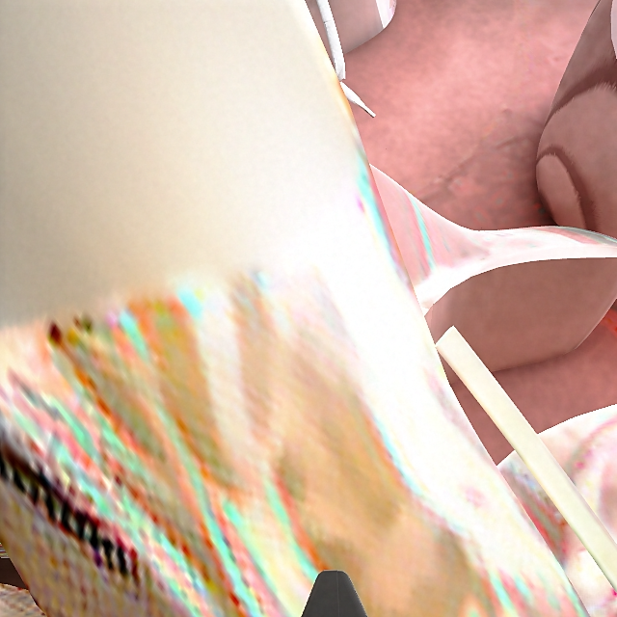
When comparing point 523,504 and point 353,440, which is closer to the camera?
point 353,440

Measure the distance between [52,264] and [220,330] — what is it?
3.1 cm

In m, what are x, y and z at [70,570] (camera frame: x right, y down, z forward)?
(-0.052, 0.057, 0.127)

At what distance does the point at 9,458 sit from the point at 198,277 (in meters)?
0.053

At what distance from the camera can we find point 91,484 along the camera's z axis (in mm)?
117

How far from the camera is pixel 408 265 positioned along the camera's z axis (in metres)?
0.231

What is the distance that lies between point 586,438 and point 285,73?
0.150 meters

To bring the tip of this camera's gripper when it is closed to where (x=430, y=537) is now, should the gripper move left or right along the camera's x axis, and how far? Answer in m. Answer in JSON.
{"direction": "right", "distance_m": 0.025}

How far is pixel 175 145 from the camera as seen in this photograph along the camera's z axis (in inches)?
3.89

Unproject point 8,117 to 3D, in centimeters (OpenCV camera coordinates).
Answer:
(-4.5, -2.9, 8.8)

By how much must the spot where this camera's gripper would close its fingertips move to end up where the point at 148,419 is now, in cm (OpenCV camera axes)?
(-3.5, -2.8, 1.1)

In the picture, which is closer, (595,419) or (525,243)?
(595,419)

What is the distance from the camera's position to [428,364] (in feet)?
0.468

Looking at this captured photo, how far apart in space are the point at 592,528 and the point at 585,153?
0.722 feet

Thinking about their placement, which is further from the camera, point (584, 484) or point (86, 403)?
point (584, 484)

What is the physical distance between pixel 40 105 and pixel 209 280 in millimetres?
39

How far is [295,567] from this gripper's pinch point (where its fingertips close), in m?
0.027

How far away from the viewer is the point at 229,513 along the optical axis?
0.120 metres

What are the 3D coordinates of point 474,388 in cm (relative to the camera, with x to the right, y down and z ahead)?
(3.9, 1.9, 13.6)

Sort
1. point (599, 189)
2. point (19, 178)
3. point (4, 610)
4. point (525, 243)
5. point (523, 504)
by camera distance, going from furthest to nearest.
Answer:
point (599, 189), point (525, 243), point (4, 610), point (523, 504), point (19, 178)

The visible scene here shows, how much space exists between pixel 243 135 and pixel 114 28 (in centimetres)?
2.7

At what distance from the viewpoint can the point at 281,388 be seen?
0.118 m

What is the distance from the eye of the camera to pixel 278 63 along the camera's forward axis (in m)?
0.105

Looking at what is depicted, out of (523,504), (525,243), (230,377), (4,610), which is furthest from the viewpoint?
(525,243)

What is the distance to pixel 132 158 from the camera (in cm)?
9.6

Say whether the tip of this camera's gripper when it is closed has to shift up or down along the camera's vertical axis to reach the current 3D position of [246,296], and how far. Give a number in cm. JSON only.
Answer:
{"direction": "up", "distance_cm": 5.2}

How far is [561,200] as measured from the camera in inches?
14.09
